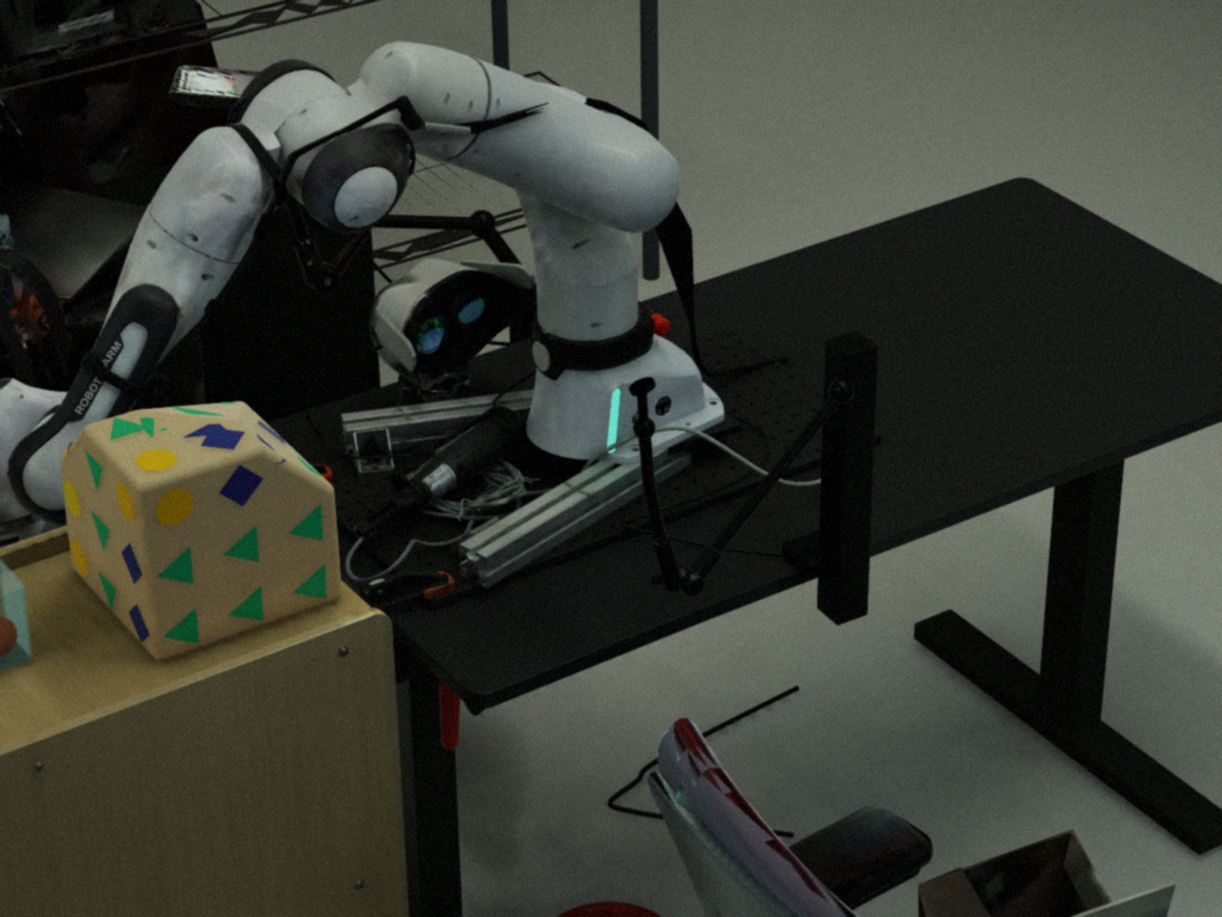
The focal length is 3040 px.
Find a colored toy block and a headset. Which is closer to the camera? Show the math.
Colored toy block: at (219, 510), depth ≈ 253.9 cm
Headset: at (448, 329), depth ≈ 348.0 cm
Depths: 253.9 < 348.0
Closer to the camera: colored toy block
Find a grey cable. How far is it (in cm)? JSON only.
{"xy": [483, 494], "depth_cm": 334.1}
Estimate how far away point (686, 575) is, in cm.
304.2
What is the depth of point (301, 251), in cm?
349.6
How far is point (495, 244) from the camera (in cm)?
365.9
